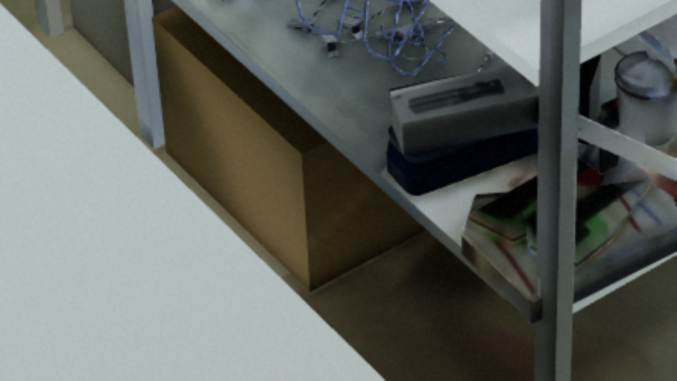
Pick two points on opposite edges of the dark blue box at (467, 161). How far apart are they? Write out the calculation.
Actual span ≈ 20.2 cm
Opposite edges: (385, 160), (512, 162)
Span in pixels = √((512 - 385)² + (162 - 160)²) = 127 px
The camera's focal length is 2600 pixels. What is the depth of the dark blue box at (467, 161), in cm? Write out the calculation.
Depth = focal length · actual span / span in pixels = 2600 · 20.2 / 127 = 413.5 cm
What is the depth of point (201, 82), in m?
4.551
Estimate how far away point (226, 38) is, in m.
4.376
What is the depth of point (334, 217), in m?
4.455
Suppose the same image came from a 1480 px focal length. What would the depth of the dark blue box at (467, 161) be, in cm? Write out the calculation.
Depth = focal length · actual span / span in pixels = 1480 · 20.2 / 127 = 235.4 cm
